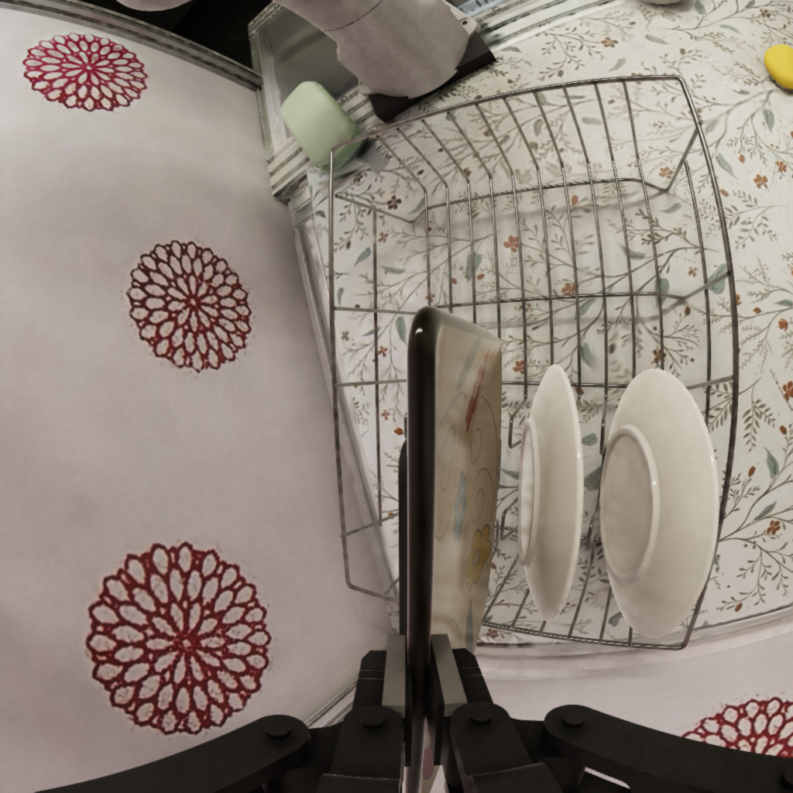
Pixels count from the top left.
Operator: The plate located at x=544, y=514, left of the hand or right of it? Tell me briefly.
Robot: From what I can see, right.
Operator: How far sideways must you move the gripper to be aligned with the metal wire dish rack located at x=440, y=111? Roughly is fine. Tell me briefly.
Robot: 3 cm right, roughly.
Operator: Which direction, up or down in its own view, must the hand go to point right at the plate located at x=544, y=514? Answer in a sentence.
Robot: Move up in the image.
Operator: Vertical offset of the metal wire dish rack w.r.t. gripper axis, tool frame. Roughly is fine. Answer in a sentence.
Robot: The metal wire dish rack is 34 cm up.
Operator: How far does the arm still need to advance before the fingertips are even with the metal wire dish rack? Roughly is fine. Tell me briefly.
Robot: About 15 cm along the axis.
